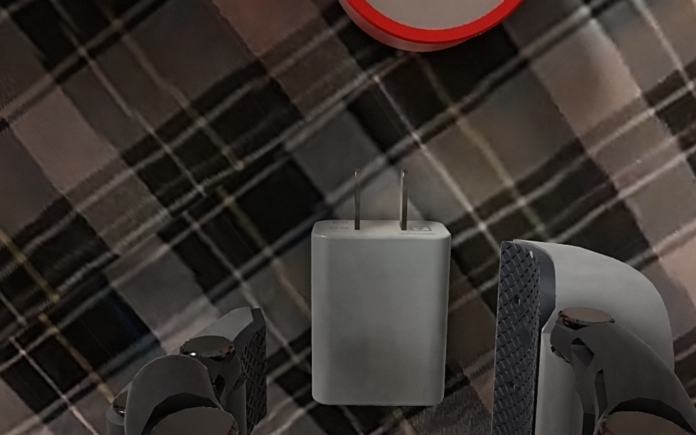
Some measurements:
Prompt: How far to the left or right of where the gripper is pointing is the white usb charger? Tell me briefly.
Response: Around 0.4 cm to the right.

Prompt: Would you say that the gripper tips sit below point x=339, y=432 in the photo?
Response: No.

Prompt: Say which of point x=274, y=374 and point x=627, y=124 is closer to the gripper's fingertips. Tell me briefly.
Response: Point x=274, y=374 is nearer.

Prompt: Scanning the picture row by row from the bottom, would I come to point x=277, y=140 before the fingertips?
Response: No.

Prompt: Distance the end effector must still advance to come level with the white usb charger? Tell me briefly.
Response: Estimated 0.7 cm.

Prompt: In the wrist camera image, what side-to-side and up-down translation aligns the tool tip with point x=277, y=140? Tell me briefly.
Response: Jog 2.7 cm to the left and 4.7 cm up.

